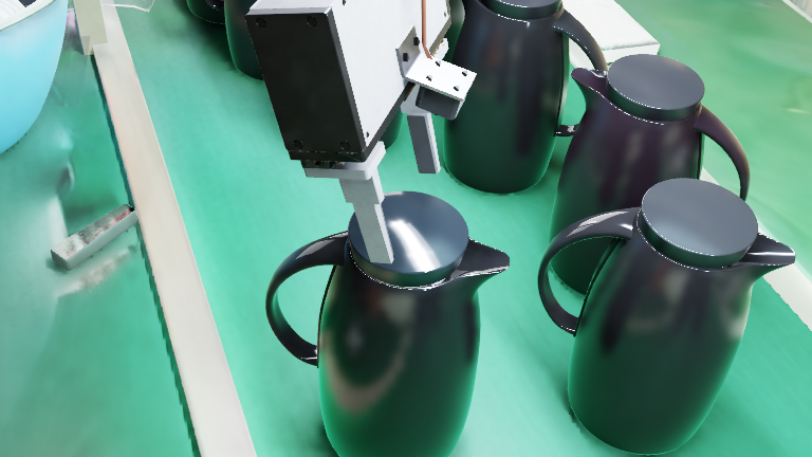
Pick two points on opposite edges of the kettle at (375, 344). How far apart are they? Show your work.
Real size ≈ 15.2 cm
Opposite edges: (278, 340), (478, 350)
Apparent size = √((478 - 278)² + (350 - 340)²) = 200 px
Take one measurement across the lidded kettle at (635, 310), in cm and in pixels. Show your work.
Real size ≈ 15.4 cm
Opposite edges: (542, 257), (731, 364)
Apparent size = √((731 - 542)² + (364 - 257)²) = 217 px
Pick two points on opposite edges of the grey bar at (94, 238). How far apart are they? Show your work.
Real size ≈ 8.7 cm
Opposite edges: (55, 262), (136, 213)
Apparent size = √((136 - 55)² + (262 - 213)²) = 95 px
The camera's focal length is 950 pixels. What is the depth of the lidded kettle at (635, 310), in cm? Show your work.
Depth = focal length × real size / apparent size = 950 × 15.4 / 217 = 67.4 cm
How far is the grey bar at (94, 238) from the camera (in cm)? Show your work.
Depth = focal length × real size / apparent size = 950 × 8.7 / 95 = 87.0 cm
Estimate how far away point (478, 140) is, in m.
0.920
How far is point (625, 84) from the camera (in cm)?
75.1
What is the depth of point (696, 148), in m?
0.769
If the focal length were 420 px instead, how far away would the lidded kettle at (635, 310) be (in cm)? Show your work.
Depth = focal length × real size / apparent size = 420 × 15.4 / 217 = 29.8 cm
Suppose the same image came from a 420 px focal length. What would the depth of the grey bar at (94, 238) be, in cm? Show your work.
Depth = focal length × real size / apparent size = 420 × 8.7 / 95 = 38.5 cm
